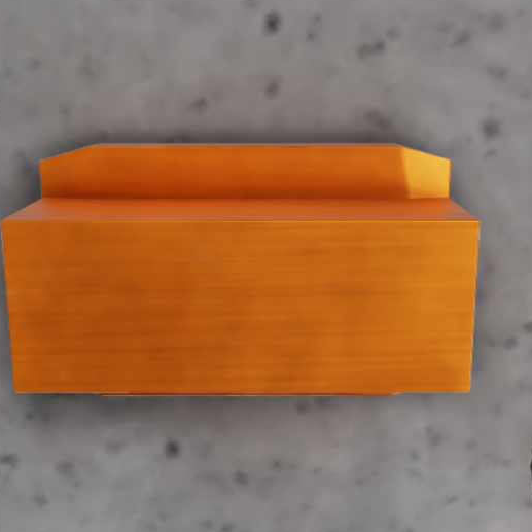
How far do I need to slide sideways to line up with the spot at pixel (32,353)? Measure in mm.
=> left by 27 mm
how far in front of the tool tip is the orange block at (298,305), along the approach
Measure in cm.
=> about 1.5 cm
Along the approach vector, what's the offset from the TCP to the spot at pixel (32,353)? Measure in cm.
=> about 1.2 cm
